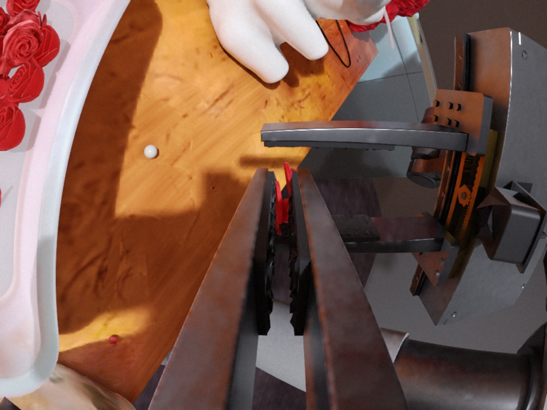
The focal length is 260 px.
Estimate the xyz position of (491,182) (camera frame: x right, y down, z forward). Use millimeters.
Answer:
(99, -10, 87)

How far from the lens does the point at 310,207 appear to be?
60 mm

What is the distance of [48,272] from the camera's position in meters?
0.083

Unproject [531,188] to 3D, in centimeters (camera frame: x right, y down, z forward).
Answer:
(12.9, -0.8, 8.2)

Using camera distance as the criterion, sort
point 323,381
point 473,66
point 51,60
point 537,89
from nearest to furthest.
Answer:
point 323,381 → point 537,89 → point 473,66 → point 51,60

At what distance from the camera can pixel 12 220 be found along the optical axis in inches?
4.21

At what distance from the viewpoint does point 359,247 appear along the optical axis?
0.109 meters

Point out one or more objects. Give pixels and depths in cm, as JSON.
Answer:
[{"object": "red rose", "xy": [29, 49], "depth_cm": 8.7}]

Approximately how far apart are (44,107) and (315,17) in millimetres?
247

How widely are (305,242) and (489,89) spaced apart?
0.115 metres

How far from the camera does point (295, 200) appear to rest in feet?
0.214

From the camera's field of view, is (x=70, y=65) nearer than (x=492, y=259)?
No

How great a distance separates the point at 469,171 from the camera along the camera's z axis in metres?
0.100

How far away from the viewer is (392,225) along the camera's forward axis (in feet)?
0.394

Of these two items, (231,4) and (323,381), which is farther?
(231,4)

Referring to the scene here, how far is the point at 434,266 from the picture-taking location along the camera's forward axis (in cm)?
11.5

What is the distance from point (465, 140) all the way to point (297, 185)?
0.079 meters

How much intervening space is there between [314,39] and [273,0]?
5.5 cm
